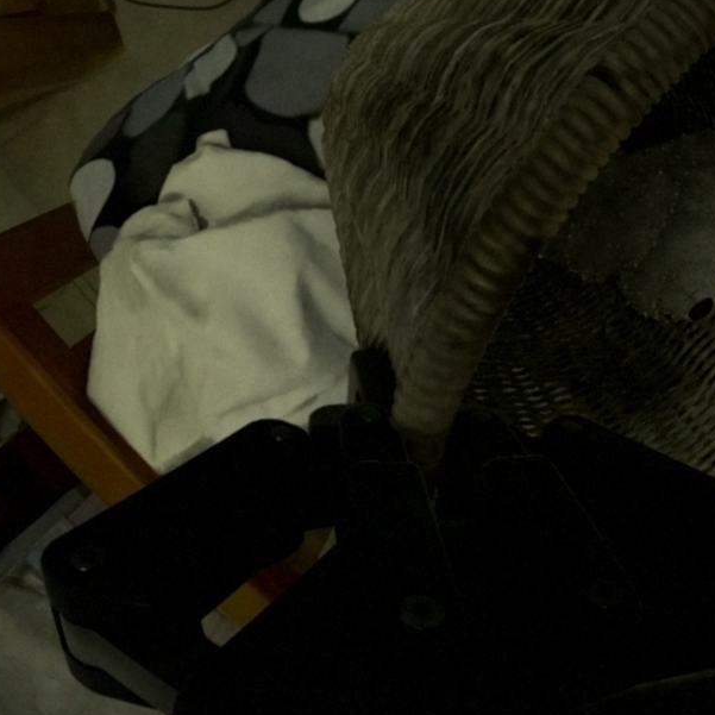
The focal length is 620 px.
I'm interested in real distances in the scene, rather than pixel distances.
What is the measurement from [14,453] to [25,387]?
59.98 inches

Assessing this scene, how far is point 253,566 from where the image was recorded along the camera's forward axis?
0.380 feet

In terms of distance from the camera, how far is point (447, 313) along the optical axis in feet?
0.353

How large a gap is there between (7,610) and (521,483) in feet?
4.834

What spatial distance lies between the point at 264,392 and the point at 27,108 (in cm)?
146.4

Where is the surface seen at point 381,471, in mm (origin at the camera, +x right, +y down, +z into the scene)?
(4, 19, 101)

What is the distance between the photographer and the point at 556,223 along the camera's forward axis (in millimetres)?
99

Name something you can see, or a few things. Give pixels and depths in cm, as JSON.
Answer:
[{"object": "woven basket", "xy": [413, 101], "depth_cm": 17.9}]

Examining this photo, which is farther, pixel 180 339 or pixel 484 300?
pixel 180 339

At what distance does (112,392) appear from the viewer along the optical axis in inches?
19.89

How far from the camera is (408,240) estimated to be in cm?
15.2

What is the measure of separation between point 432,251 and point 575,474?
0.190ft

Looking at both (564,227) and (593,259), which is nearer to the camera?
(593,259)

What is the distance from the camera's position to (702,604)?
0.081 metres

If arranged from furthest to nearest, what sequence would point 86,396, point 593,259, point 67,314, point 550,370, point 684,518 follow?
point 67,314
point 86,396
point 550,370
point 593,259
point 684,518

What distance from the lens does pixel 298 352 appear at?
41.9 cm

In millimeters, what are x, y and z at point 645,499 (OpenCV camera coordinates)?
(56, 28, 110)

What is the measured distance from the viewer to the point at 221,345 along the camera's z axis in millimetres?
414
